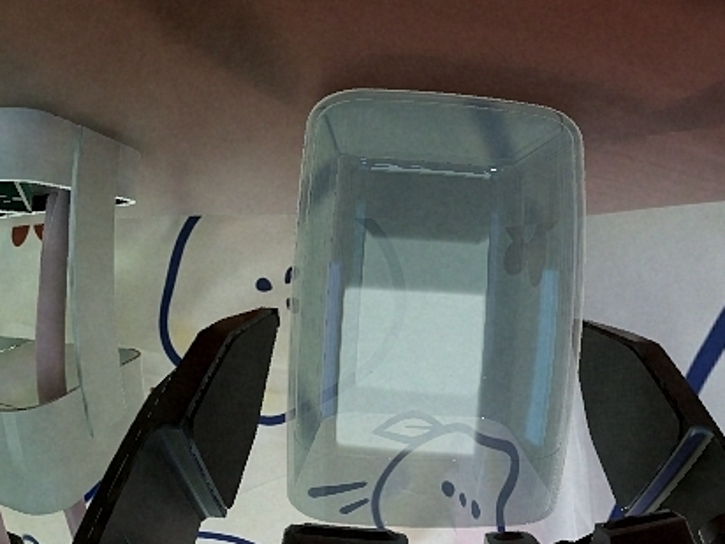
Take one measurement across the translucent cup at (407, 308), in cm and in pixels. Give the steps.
True span ≈ 6.5 cm
Edge pixels: (290, 302), (582, 319)
Span in pixels = √((582 − 290)² + (319 − 302)²) = 292 px
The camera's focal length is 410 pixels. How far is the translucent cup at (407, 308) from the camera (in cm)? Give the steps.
Distance = focal length × true span / span in pixels = 410 × 6.5 / 292 = 9.1 cm
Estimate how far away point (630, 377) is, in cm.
7.5
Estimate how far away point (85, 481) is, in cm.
9.4
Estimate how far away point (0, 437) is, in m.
0.070
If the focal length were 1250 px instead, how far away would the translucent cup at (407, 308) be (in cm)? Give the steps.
Distance = focal length × true span / span in pixels = 1250 × 6.5 / 292 = 27.8 cm
